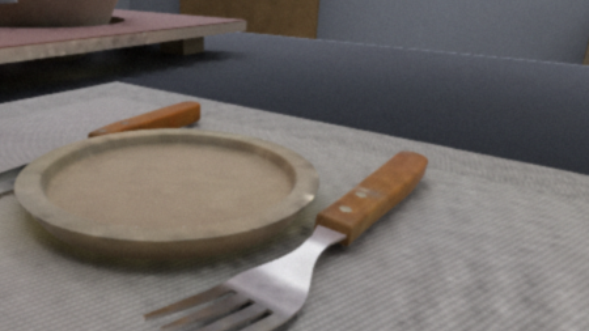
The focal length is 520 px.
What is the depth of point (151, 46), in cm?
70.2
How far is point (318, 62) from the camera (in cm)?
60.3
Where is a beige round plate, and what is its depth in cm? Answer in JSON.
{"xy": [107, 211], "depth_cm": 20.4}
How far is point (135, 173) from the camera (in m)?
0.242
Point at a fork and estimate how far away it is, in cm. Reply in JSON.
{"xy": [275, 295], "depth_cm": 15.9}
